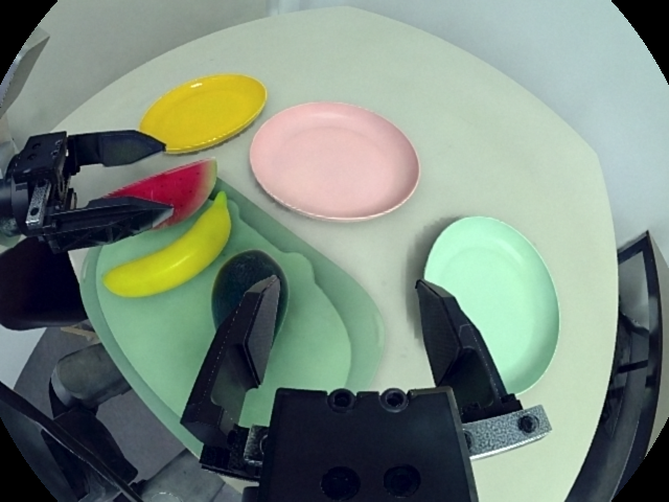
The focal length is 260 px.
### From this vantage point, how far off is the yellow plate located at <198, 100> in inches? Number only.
12.7

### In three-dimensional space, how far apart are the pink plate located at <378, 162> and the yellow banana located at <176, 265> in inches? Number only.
9.7

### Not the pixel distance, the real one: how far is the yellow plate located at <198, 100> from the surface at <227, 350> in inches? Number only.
16.4

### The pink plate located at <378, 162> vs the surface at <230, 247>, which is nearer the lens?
surface at <230, 247>

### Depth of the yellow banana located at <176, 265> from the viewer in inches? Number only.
7.1

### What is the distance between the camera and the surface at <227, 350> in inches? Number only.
2.7

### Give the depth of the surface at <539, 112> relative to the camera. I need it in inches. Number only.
20.9

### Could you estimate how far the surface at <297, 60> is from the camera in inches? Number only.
16.5

